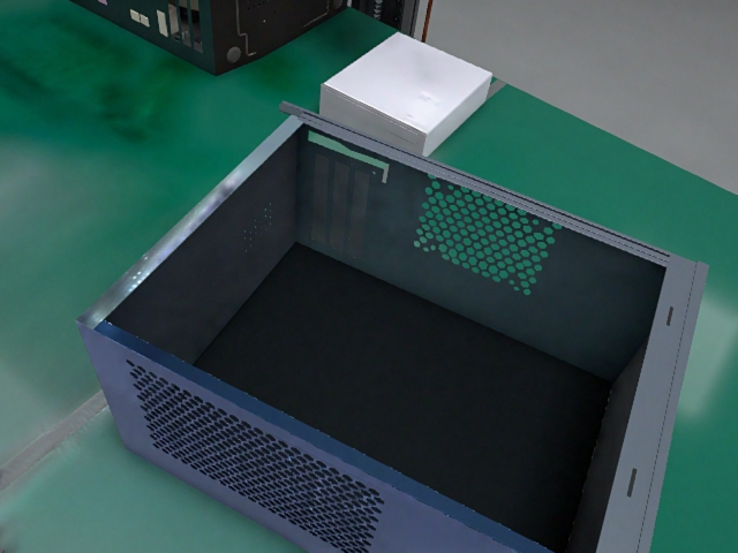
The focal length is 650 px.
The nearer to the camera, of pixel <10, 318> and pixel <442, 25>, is pixel <10, 318>.
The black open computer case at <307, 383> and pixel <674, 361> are 28.1 cm apart.
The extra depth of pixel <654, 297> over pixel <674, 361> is 9.3 cm.
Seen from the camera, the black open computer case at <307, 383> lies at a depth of 54.4 cm.
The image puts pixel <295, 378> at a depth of 54.6 cm.
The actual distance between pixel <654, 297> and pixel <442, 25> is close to 225.3 cm.
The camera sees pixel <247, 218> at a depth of 52.9 cm.
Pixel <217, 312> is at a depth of 55.1 cm.
